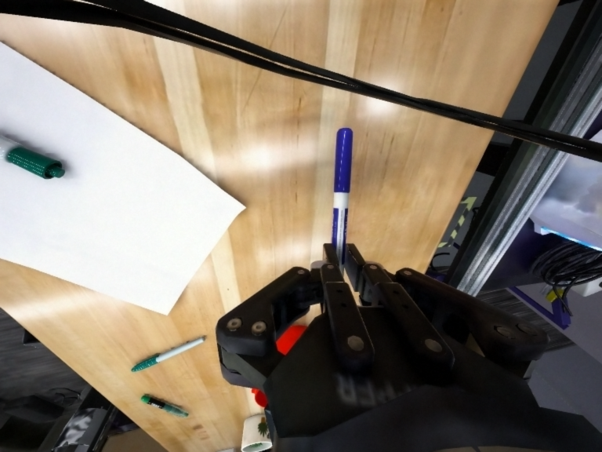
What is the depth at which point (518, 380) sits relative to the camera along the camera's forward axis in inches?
2.45

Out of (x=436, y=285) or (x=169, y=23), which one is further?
(x=436, y=285)

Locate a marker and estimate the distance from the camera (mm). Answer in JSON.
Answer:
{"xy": [339, 202], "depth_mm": 152}

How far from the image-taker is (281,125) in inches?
7.38

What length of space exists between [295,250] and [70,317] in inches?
12.51

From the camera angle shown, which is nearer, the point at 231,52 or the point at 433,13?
the point at 231,52

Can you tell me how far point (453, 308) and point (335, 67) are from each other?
0.648 feet

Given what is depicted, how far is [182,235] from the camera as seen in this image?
229 mm

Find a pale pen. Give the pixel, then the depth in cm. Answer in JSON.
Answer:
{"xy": [179, 349], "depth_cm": 32.7}

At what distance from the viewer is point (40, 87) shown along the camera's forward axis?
14.7 centimetres

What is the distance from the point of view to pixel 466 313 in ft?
0.293

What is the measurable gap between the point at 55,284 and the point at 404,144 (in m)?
0.440

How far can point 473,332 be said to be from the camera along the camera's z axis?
0.084 metres

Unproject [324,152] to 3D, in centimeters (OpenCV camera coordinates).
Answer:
(2.5, -7.7, 20.6)

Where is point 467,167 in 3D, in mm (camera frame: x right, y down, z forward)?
(205, -72, 242)

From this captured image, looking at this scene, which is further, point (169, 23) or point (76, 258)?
point (76, 258)

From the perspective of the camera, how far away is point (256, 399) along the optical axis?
1.005ft

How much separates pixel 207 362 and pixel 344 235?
0.397 metres

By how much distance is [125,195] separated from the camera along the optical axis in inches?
7.76
